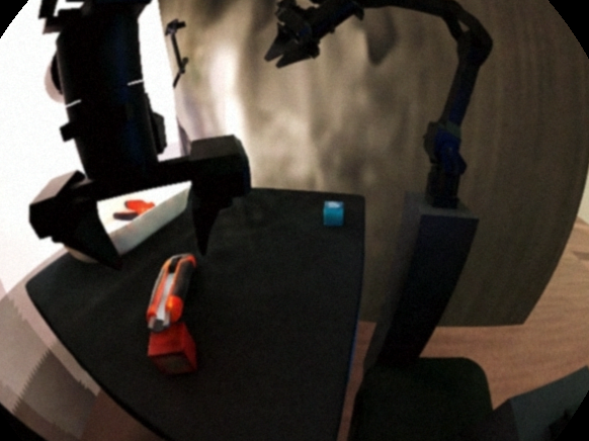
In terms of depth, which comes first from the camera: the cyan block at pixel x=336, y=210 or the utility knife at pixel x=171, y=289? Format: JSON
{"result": "utility knife"}
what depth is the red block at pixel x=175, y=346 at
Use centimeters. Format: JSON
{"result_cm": 14.1}
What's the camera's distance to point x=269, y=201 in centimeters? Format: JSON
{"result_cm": 48.2}
